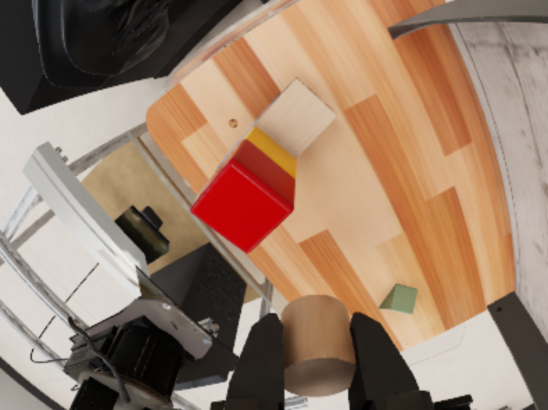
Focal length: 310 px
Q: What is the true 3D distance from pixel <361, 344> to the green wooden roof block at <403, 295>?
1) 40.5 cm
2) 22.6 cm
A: 2
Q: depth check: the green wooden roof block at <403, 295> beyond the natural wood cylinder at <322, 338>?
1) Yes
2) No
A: 1
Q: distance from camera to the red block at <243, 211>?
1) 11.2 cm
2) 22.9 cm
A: 1
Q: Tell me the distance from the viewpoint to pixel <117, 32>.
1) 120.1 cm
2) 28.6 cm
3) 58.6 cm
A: 2
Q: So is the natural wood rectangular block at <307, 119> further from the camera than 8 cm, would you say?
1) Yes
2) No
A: 1
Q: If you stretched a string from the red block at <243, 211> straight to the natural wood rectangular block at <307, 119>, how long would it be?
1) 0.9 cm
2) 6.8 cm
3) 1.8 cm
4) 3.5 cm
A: 2
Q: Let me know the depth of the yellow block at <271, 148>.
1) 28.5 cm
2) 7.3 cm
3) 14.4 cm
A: 3
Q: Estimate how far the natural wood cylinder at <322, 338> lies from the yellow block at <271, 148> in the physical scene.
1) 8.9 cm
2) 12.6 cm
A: 1
